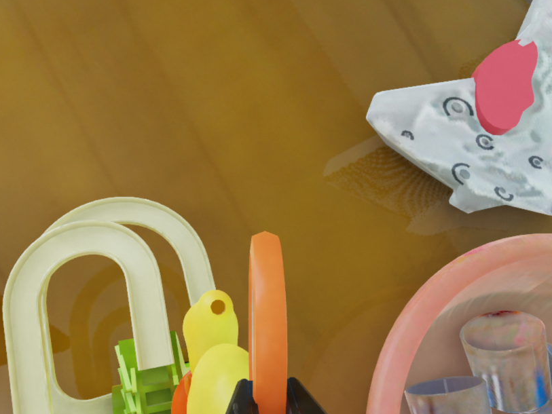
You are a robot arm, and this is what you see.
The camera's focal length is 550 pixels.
> Distance of the toy slide track near (x=192, y=402) from the lens?
18.5 cm
> Estimate the real-world distance between the toy slide track near (x=192, y=402) and the white plastic wrapper near (x=514, y=107).
34.0 cm
> Say the depth of point (x=497, y=142).
42.2 cm
> Am I right that point (x=166, y=371) is closer to the camera than point (x=411, y=92), or not?
Yes
> Please give distance of point (x=256, y=294) from point (x=497, y=142).
37.2 cm
